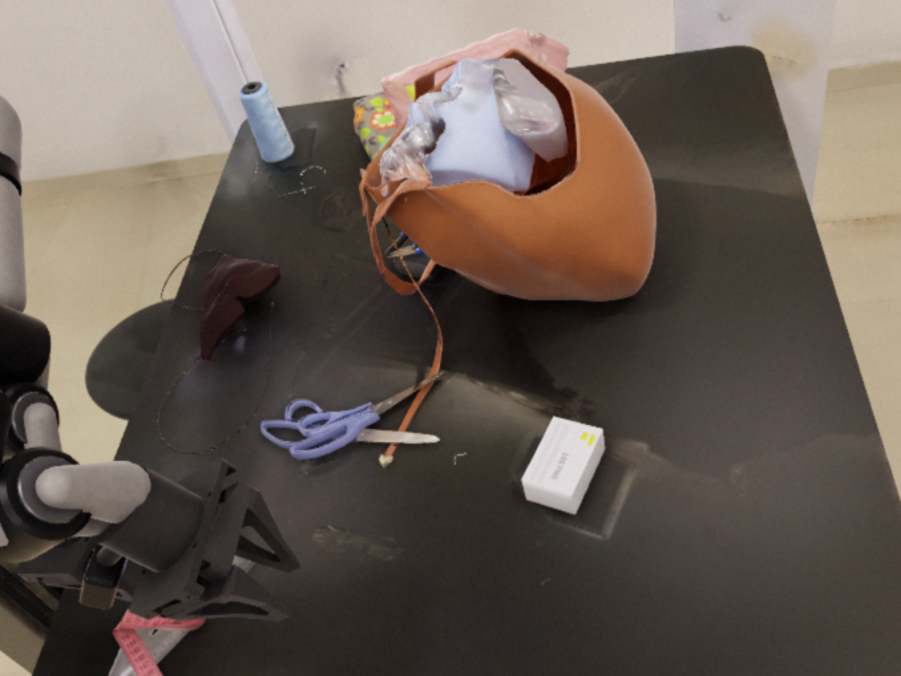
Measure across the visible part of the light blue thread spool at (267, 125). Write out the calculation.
Physical size ~ 11.7 cm
Endpoints: (250, 82), (281, 160)
Size in pixels = sqrt((281 - 250)**2 + (160 - 82)**2) = 84 px
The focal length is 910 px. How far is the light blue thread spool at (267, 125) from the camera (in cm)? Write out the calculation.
Distance from the camera = focal length * physical size / size in pixels = 910 * 11.7 / 84 = 126.8 cm
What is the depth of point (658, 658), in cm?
76.5
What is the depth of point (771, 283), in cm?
102.2
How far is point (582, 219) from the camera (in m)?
0.87
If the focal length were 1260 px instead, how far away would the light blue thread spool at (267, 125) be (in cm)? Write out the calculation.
Distance from the camera = focal length * physical size / size in pixels = 1260 * 11.7 / 84 = 175.5 cm
